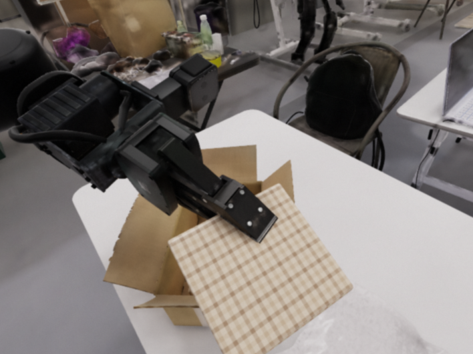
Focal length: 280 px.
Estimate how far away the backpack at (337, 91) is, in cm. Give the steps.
Actual span ≈ 38.4 cm
Opposite edges: (330, 58), (349, 139)
Span in the image = √((349 − 330)² + (139 − 58)²) = 83 px
Distance = focal length × actual span ÷ span in the image = 280 × 38.4 ÷ 83 = 129.5 cm
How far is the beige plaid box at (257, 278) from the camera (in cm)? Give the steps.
Actual span ≈ 10.2 cm
Opposite edges: (200, 308), (323, 244)
Span in the image = √((323 − 200)² + (308 − 244)²) = 139 px
Distance = focal length × actual span ÷ span in the image = 280 × 10.2 ÷ 139 = 20.5 cm
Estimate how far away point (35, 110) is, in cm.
25.5
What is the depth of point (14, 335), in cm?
129.0
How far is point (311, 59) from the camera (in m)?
1.46
